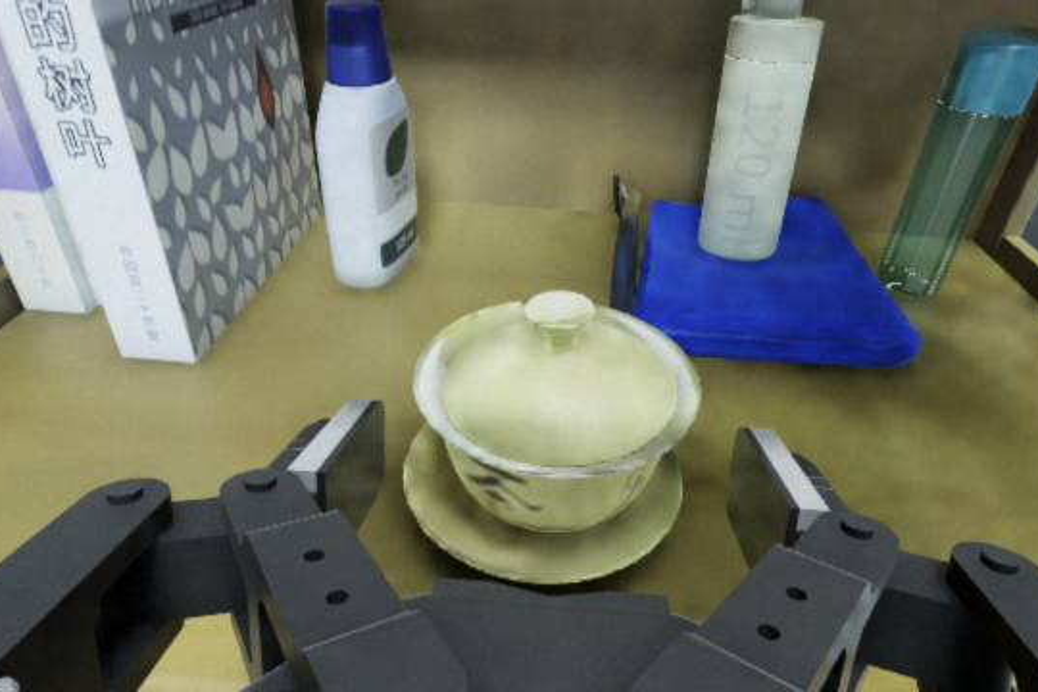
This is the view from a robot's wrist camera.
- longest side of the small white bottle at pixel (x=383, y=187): 10.2cm.
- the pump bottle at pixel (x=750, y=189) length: 10.5cm.
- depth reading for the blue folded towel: 32.4cm.
